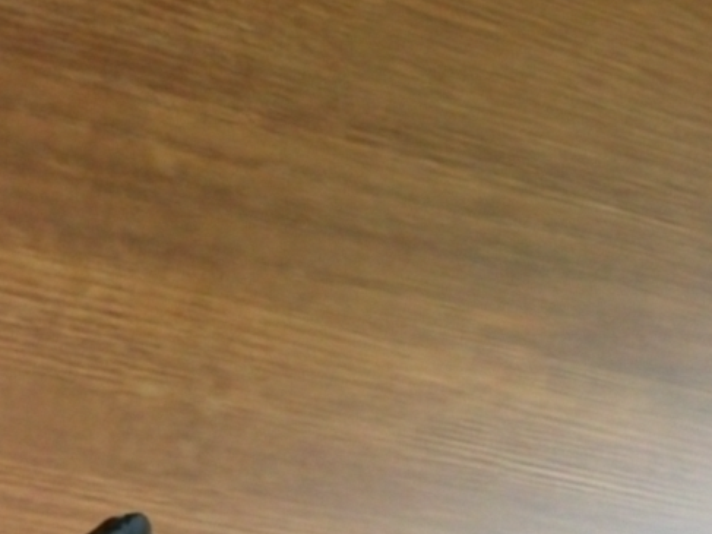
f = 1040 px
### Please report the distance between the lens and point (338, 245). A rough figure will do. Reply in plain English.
In this image, the depth of point (338, 245) is roughly 9 inches.

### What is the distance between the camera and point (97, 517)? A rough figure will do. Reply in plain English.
Point (97, 517) appears at a camera distance of 9 inches.

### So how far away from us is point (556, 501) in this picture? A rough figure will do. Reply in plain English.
Point (556, 501) lies at roughly 10 inches from the camera.

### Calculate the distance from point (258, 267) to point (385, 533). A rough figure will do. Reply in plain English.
The distance from point (258, 267) to point (385, 533) is 3 inches.

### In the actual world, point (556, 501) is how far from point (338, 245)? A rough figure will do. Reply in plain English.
The 3D distance between point (556, 501) and point (338, 245) comes to 3 inches.

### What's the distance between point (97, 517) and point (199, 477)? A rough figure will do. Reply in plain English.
Between point (97, 517) and point (199, 477), the distance is 1 inch.

